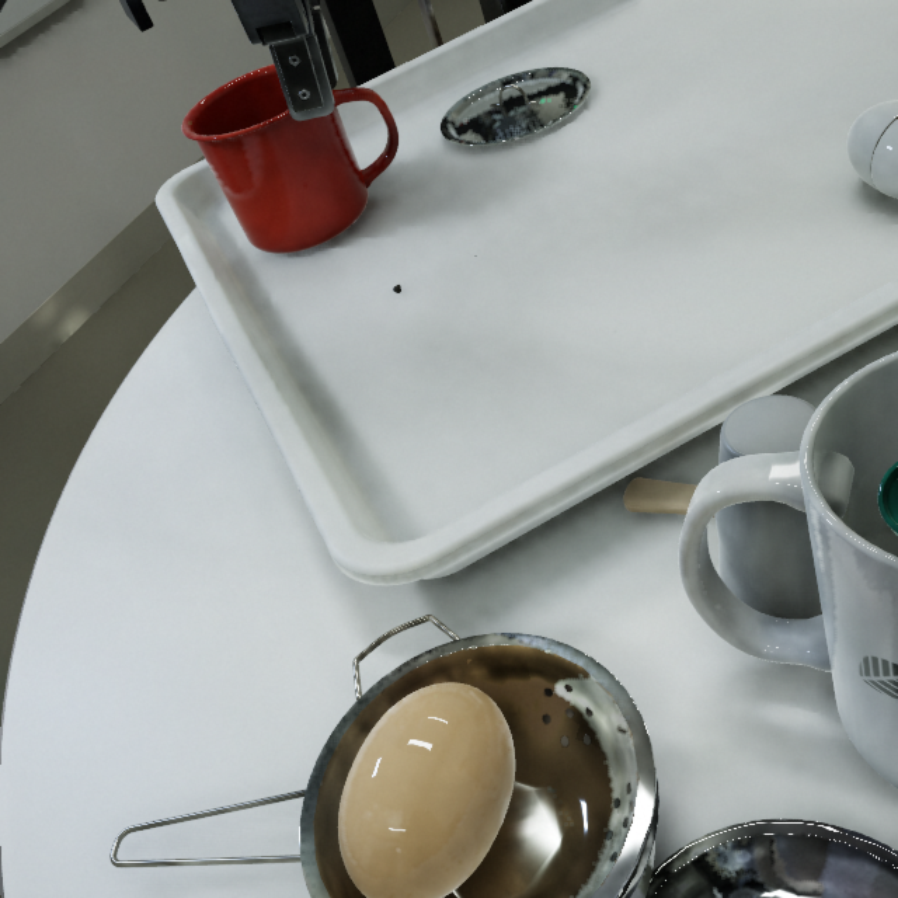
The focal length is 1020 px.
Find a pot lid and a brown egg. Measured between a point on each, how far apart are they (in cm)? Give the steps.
Pot lid: at (494, 114), depth ≈ 66.0 cm
Brown egg: at (427, 773), depth ≈ 26.8 cm
Offset across the image ≈ 30.3 cm
Depth offset = 66.0 - 26.8 = 39.2 cm
Straight-line distance = √(offset across the image² + depth offset²) = √(30.3² + 39.2²) = 49.5 cm
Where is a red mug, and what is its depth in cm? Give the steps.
Location: (326, 194)
Edge pixels: (224, 193), (381, 98)
Size in the image = √((381 - 224)² + (193 - 98)²) = 184 px
Actual size ≈ 10.7 cm
Depth = focal length · actual size / size in the image = 1020 · 10.7 / 184 = 59.3 cm
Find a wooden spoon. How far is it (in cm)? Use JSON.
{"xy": [678, 494], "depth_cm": 37.3}
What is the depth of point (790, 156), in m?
0.521
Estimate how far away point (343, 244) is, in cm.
60.0
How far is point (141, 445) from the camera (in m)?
0.518
